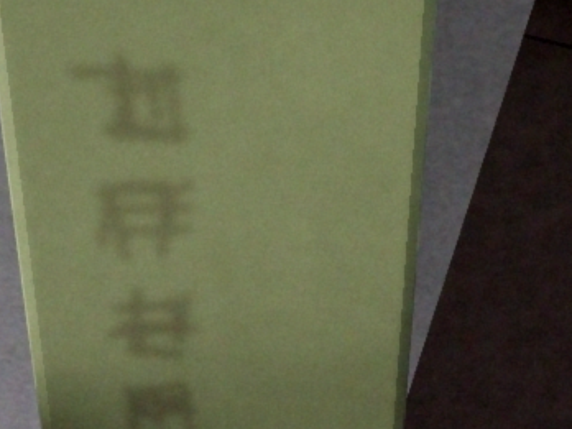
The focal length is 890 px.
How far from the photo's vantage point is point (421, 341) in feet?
0.846

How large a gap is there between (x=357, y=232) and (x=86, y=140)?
2.1 cm

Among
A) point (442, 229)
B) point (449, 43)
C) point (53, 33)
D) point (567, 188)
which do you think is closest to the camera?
point (53, 33)

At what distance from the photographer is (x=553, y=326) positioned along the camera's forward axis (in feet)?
3.775

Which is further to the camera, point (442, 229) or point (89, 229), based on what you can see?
point (442, 229)

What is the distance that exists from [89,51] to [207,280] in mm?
19

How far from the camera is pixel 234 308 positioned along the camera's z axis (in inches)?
2.70

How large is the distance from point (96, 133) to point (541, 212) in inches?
42.13

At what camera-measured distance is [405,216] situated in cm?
6.7

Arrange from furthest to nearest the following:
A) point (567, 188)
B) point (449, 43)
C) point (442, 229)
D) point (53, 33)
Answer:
point (567, 188) → point (442, 229) → point (449, 43) → point (53, 33)

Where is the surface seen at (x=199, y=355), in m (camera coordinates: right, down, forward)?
(-0.007, 0.011, 0.070)

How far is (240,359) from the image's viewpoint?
7.1 cm

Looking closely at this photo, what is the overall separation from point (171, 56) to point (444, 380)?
1155 millimetres

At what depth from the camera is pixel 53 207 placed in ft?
0.210

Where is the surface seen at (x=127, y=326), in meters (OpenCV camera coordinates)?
(-0.012, 0.009, 0.069)

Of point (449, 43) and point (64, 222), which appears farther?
point (449, 43)

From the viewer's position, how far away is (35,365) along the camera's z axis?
0.229ft

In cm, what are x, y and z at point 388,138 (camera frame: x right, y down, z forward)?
(0.7, -0.5, 6.4)

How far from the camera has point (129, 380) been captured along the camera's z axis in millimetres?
71

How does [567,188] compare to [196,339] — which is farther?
[567,188]

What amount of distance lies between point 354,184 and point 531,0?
172mm

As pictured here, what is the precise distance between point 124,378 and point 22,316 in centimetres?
18.6

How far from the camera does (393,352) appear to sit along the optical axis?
71 mm
